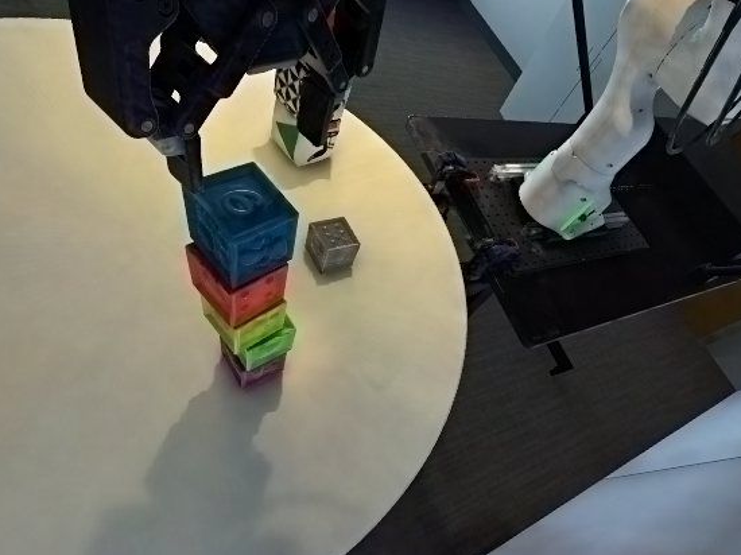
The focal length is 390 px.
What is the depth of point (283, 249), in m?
0.293
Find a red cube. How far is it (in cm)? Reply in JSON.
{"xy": [274, 282], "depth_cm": 32.6}
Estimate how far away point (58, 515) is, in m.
0.359
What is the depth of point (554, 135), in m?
1.100
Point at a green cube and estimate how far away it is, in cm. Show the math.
Location: (284, 338)
Edges: (245, 368), (294, 325)
Size in pixels = sqrt((294 - 245)**2 + (368 - 325)**2) = 65 px
True size ~ 7.0 cm
Depth = focal length * true size / size in pixels = 390 * 7.0 / 65 = 42.0 cm
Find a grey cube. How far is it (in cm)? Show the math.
Location: (330, 252)
Edges: (325, 219), (339, 269)
Size in pixels = sqrt((339 - 325)**2 + (269 - 219)**2) = 52 px
True size ~ 7.4 cm
Depth = focal length * true size / size in pixels = 390 * 7.4 / 52 = 55.5 cm
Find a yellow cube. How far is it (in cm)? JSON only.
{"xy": [245, 336], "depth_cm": 36.2}
